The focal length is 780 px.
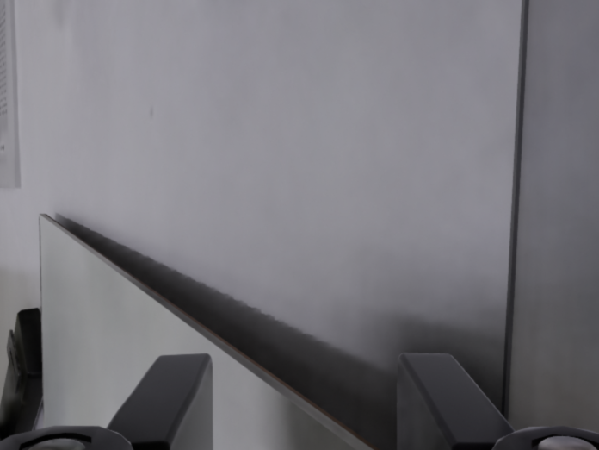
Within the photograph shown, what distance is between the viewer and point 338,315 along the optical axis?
139 mm

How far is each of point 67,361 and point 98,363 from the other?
0.058 meters

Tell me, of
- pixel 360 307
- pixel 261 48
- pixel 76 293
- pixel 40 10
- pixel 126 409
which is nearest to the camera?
pixel 126 409

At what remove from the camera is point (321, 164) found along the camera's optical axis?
0.469 feet

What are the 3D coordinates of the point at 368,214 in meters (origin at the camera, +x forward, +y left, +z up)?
(0.130, -0.011, 0.002)

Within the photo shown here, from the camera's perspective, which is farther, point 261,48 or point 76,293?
point 76,293

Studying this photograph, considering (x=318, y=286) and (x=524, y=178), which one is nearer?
(x=524, y=178)

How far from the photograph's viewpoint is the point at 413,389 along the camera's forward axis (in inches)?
3.63

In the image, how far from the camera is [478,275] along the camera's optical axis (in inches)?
4.21

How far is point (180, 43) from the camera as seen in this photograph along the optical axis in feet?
0.672

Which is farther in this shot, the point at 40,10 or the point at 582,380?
the point at 40,10

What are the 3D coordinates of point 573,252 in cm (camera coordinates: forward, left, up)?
(10.7, -3.7, -0.4)

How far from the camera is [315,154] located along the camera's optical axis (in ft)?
0.475

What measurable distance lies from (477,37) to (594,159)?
2.3 centimetres

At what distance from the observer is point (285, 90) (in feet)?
0.507

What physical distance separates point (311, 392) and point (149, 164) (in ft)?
0.348

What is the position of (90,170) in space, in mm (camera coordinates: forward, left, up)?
(291, 77, 20)

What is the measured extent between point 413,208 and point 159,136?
11.9 cm

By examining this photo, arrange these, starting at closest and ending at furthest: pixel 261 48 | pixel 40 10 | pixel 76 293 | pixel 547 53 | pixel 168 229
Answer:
pixel 547 53
pixel 261 48
pixel 168 229
pixel 76 293
pixel 40 10

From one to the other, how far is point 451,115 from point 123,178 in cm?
16.3

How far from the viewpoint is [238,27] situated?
0.173 meters

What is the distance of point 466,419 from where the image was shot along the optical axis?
3.03 inches

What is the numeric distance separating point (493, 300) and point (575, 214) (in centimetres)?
1.6
